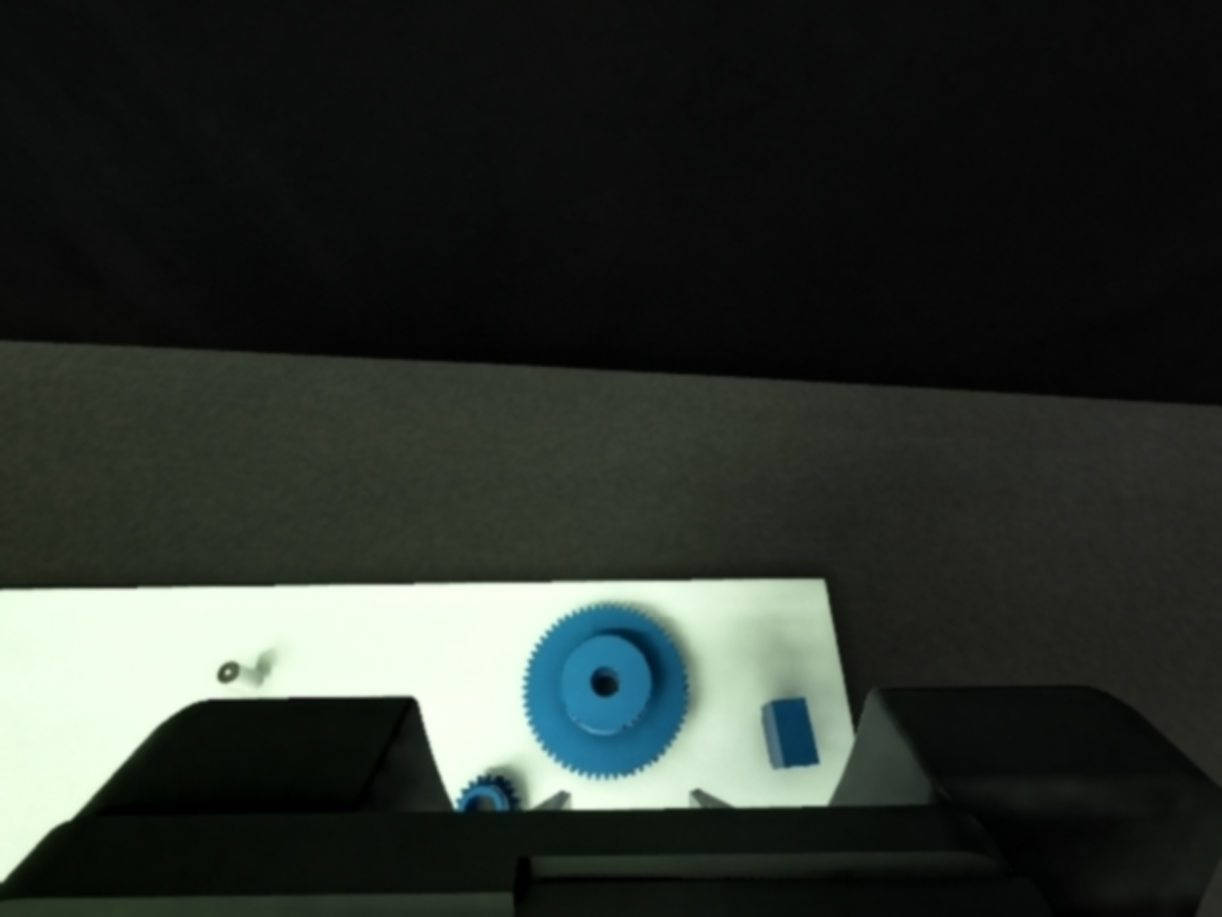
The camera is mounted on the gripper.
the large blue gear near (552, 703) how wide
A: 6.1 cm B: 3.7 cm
A
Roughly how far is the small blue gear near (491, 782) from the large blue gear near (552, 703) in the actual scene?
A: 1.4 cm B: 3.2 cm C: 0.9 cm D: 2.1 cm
B
